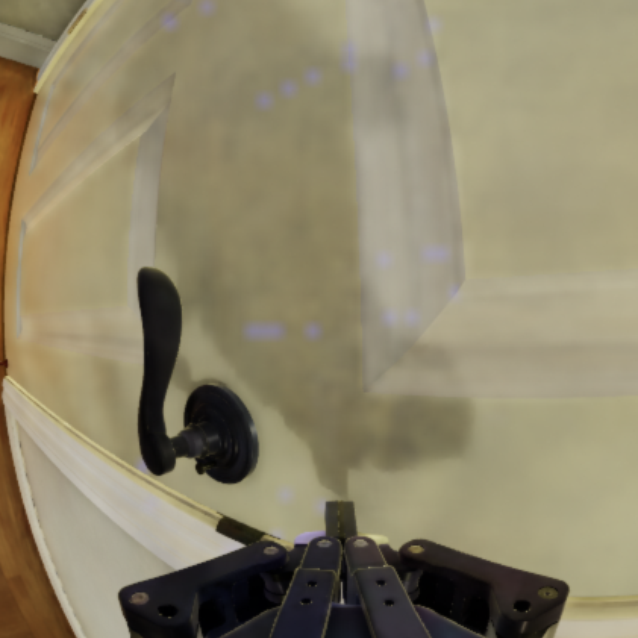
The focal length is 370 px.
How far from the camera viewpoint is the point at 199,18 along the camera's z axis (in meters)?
0.251

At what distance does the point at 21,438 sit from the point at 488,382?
920 millimetres

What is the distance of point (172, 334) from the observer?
0.577 ft

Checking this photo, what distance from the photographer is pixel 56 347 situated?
0.417m

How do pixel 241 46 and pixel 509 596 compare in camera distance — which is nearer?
pixel 509 596

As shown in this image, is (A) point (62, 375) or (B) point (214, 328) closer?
(B) point (214, 328)

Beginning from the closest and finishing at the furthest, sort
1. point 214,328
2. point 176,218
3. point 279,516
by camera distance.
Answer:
point 279,516
point 214,328
point 176,218

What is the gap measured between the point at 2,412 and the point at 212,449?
93.4 cm

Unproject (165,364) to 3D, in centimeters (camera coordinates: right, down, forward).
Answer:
(-7.7, 2.3, 17.5)

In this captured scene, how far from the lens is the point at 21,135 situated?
28.26 inches

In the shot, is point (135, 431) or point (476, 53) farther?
point (135, 431)

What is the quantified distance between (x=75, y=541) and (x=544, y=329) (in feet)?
2.348

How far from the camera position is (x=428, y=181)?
6.13 inches

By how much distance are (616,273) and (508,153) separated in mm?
65

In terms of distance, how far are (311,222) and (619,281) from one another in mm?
144

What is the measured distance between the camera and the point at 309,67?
18.2 centimetres

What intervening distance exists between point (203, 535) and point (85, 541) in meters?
0.386

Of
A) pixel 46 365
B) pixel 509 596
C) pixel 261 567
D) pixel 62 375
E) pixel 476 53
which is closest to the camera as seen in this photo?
pixel 509 596

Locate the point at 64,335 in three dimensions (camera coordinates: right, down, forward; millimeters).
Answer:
(-342, 27, 419)

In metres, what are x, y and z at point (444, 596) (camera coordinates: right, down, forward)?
(0.041, 0.095, 0.097)

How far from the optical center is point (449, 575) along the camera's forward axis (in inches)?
3.59

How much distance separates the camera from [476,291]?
143 mm

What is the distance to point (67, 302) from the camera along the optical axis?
386 mm
